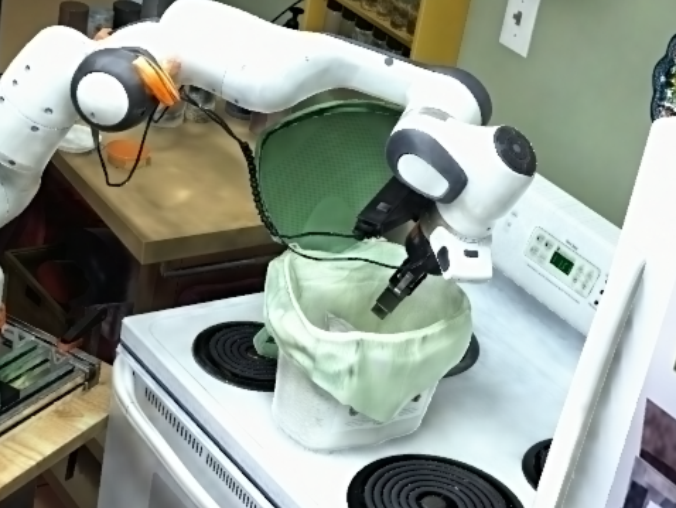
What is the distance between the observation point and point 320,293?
2.25 meters

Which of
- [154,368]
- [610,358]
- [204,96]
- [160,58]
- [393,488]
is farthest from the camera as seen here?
[204,96]

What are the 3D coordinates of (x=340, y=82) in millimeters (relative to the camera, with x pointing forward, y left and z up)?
(2077, -3, 219)

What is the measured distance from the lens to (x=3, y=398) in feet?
7.93

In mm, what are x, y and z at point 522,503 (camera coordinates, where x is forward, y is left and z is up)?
(2199, -251, -339)

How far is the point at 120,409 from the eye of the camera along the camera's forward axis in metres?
2.49

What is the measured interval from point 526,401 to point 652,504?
1.01 meters

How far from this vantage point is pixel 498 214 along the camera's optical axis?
2.00 metres

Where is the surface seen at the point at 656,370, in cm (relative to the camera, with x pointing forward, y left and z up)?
(139.6, -27.7, -10.1)

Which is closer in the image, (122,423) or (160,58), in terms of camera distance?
(160,58)

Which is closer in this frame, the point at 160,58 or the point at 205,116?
the point at 160,58

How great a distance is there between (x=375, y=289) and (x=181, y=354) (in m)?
0.32

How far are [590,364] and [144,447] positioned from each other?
1.15m

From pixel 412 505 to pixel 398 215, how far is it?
0.39 metres

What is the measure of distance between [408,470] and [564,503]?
0.70 metres

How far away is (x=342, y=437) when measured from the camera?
2.22 m

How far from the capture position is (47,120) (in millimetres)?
2107

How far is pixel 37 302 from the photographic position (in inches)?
128.17

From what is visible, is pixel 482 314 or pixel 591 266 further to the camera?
pixel 482 314

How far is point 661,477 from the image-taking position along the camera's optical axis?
141.0 cm

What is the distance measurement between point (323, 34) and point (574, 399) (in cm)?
76.6

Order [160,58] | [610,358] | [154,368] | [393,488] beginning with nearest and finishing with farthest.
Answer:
1. [610,358]
2. [160,58]
3. [393,488]
4. [154,368]

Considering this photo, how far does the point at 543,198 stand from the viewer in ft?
8.23
